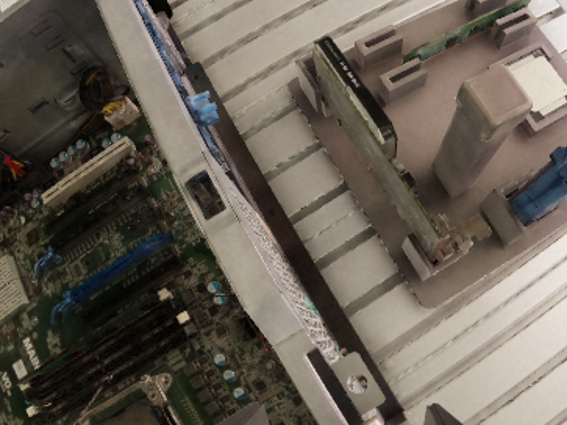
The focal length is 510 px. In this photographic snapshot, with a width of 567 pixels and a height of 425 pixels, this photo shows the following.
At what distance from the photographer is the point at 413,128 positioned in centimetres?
37.4

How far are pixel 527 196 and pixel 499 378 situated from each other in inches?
5.44

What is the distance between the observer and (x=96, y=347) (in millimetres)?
348

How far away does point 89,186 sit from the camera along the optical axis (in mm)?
384

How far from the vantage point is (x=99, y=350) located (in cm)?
35.2

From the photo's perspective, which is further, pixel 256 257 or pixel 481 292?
pixel 481 292

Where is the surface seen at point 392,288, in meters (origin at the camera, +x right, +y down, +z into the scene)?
(0.081, 0.056, 0.368)

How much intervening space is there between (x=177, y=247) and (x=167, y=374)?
9.0 cm

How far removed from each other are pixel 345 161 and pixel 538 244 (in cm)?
16.4

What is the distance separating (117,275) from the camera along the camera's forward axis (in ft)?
1.175

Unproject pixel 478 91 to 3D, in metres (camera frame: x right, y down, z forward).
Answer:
(0.093, -0.060, 0.227)

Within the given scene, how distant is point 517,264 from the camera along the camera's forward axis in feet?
1.171

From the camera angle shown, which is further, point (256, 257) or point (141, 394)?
point (141, 394)

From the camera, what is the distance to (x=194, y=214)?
205 mm

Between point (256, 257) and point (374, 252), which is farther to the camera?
point (374, 252)

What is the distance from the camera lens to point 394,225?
358 millimetres

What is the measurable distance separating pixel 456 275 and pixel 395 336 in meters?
0.062
